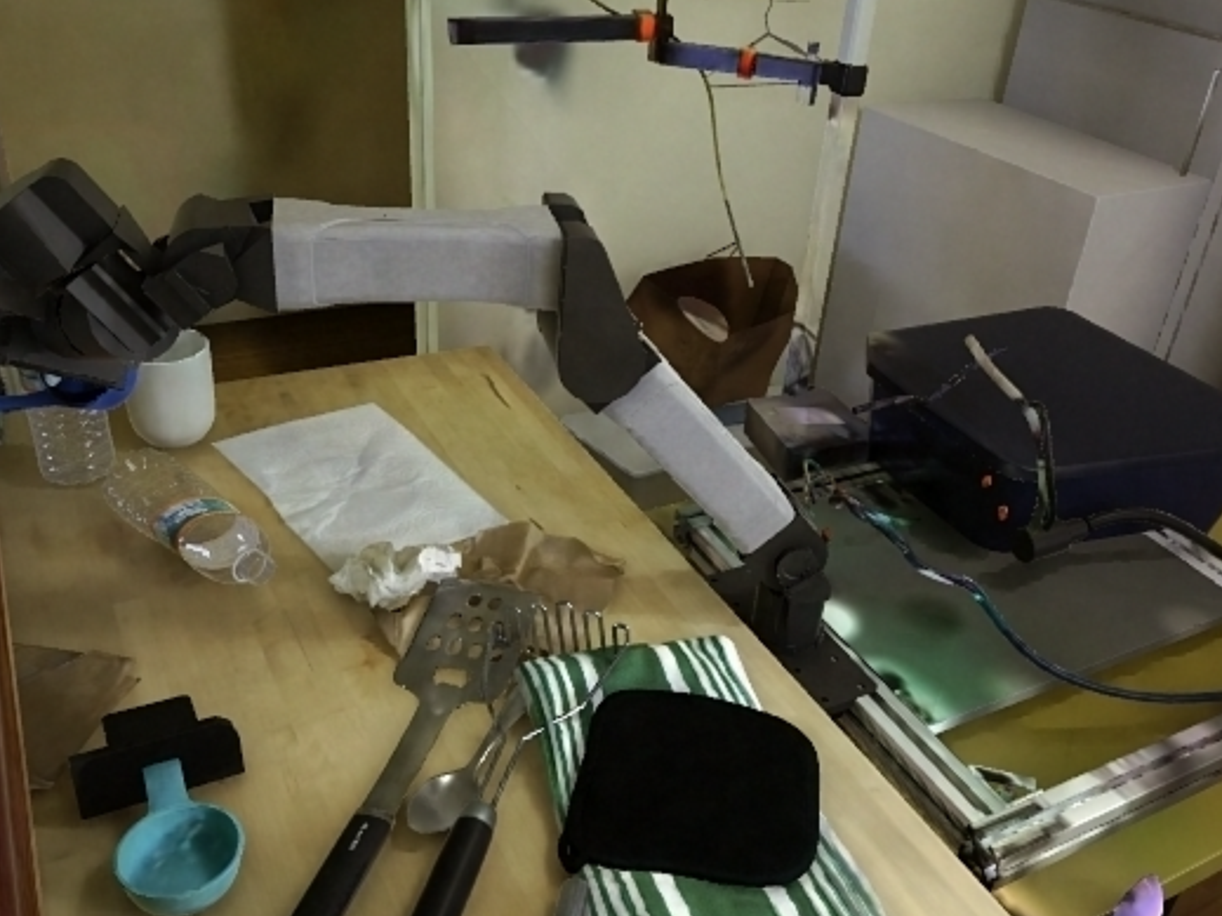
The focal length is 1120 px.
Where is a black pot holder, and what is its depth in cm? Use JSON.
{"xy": [759, 797], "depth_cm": 75.8}
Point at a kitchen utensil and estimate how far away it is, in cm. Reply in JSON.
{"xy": [446, 903], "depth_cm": 66.8}
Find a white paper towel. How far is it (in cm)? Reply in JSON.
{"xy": [321, 486], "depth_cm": 107.2}
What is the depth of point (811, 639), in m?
1.000
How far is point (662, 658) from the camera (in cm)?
87.4
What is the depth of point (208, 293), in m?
0.682
